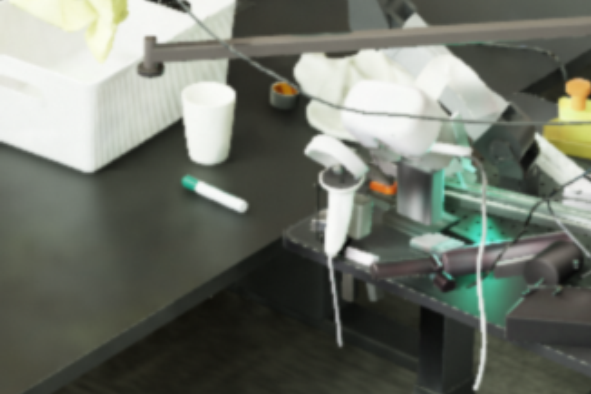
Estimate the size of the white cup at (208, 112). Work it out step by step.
Physical span ≈ 12.9 cm
Edges: (208, 82), (208, 165)
Apparent span = 165 − 82 = 83 px
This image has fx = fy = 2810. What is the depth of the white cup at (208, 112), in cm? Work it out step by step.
Distance = focal length × physical span ÷ apparent span = 2810 × 12.9 ÷ 83 = 436.7 cm
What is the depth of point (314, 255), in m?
4.052
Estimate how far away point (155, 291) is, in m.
4.012
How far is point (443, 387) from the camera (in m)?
4.410
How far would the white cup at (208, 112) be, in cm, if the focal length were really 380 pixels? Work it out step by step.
Distance = focal length × physical span ÷ apparent span = 380 × 12.9 ÷ 83 = 59.1 cm
